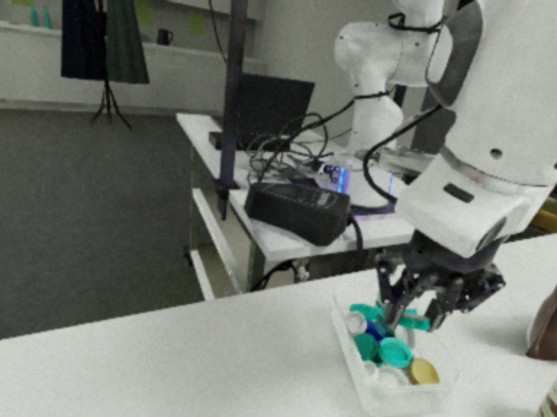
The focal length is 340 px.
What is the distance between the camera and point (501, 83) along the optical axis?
208mm

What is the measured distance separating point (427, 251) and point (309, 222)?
0.357 m

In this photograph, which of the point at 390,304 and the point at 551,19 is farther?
the point at 390,304

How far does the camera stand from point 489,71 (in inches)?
8.47

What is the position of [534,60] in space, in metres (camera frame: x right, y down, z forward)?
(0.151, -0.088, 0.189)

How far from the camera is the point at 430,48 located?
0.663 m

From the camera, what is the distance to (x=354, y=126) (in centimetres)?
78.3

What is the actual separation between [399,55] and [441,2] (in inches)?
4.49

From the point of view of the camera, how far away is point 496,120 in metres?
0.217

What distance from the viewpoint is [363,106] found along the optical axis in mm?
744

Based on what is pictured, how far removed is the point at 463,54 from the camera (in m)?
0.250

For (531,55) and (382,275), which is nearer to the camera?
(531,55)

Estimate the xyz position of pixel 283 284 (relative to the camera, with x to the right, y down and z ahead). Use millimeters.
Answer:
(18, 226, 1021)

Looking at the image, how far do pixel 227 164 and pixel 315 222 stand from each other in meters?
0.314

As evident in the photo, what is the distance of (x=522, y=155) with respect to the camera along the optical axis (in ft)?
0.713

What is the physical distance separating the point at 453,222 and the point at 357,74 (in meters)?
0.572

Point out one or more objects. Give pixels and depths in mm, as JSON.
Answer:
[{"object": "black case", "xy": [282, 203], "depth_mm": 672}, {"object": "green disc", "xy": [392, 354], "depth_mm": 433}, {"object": "clear lunchbox", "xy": [379, 406], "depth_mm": 362}]

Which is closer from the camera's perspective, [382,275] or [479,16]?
[479,16]
